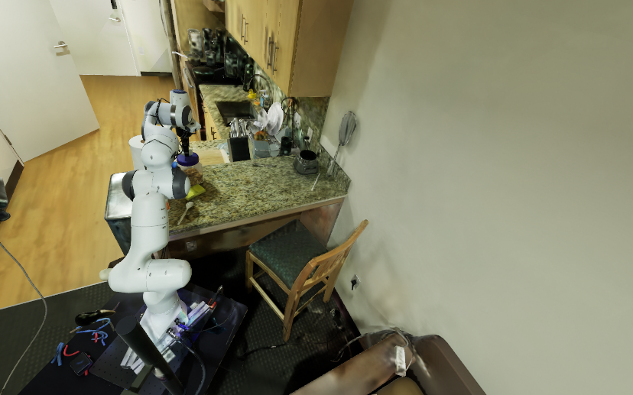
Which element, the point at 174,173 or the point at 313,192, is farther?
the point at 313,192

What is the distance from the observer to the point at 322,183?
174.9 cm

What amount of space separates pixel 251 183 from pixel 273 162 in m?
0.285

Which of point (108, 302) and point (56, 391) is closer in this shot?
point (56, 391)

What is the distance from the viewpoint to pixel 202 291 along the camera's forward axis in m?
1.289

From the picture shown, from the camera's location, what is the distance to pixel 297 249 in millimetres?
1700

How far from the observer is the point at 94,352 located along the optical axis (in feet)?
3.365

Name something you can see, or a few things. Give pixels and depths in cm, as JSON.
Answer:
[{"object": "wooden chair", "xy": [283, 257], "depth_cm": 164.5}, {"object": "grey long handled swatter", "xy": [343, 137], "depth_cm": 162.8}, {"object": "knife block", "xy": [239, 145], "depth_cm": 177.2}]

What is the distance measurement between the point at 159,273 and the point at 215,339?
18.88 inches

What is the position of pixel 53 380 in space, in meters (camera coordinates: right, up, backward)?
(-0.986, -0.683, -0.942)

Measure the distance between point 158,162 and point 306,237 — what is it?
1112mm

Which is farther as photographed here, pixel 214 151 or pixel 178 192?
pixel 214 151

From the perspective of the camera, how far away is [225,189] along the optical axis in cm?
151.8

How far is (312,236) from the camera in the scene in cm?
183.0

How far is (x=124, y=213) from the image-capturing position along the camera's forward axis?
161.3 centimetres

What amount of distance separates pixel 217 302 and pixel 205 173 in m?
0.772

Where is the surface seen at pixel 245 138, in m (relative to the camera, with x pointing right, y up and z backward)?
(-0.513, 0.419, -1.786)

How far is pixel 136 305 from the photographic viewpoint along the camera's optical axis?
3.873 feet
